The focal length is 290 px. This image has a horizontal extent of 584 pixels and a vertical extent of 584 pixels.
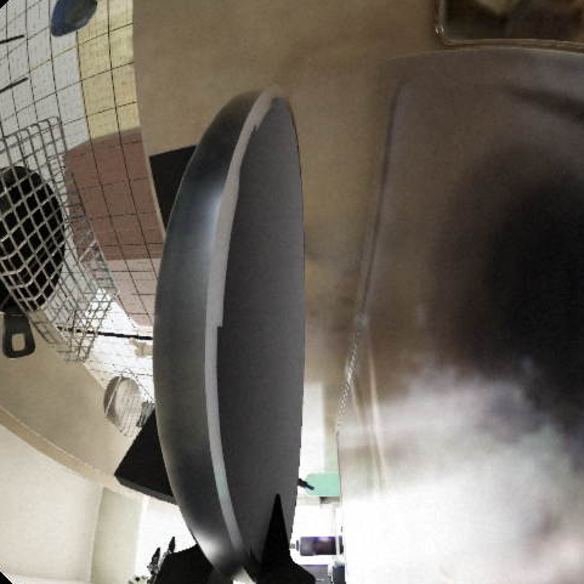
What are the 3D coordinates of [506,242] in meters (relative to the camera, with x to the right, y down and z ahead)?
(0.064, -0.015, 0.070)

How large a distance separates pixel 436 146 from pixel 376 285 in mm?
141

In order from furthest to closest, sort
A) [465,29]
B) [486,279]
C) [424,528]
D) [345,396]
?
[345,396]
[465,29]
[424,528]
[486,279]

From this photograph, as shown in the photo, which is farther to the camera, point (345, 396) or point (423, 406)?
point (345, 396)

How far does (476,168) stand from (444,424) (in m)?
0.105

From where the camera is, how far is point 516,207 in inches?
2.49

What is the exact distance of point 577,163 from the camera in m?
0.038

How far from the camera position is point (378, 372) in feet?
0.755

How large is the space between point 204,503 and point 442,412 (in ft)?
0.371

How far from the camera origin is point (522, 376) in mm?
61

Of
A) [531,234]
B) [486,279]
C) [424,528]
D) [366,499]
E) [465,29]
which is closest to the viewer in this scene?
[531,234]

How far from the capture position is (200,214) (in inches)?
1.47

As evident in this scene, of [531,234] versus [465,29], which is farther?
[465,29]

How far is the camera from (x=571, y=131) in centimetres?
3.7

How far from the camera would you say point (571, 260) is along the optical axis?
0.144 feet

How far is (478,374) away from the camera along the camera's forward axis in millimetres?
84

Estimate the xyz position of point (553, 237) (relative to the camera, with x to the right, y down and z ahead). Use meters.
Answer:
(0.063, -0.013, 0.050)

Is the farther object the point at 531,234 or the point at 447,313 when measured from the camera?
the point at 447,313

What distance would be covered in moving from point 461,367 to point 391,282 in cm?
10.5

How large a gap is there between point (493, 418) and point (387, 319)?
134 millimetres

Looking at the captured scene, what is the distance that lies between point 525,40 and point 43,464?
2.083 meters

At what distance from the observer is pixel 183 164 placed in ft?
0.288

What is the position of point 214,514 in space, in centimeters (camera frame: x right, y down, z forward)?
(-1.2, 3.2, 3.3)
